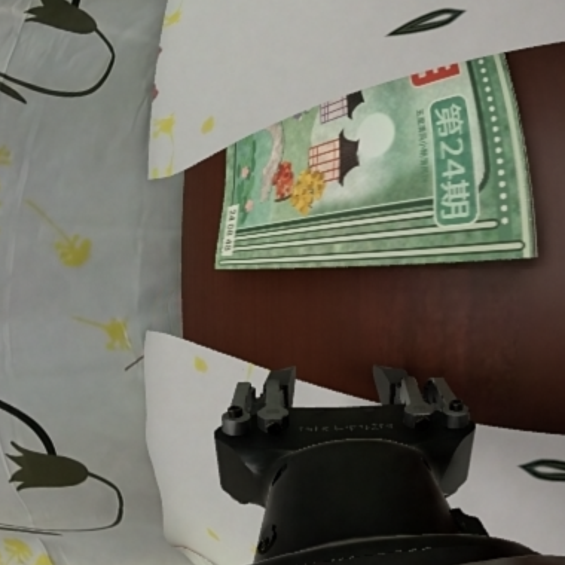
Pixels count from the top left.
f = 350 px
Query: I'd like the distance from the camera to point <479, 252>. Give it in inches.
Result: roughly 6.2 in
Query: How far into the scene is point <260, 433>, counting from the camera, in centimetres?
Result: roughly 11.4 cm
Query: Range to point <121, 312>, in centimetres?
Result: roughly 41.6 cm
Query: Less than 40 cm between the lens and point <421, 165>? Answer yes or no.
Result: yes
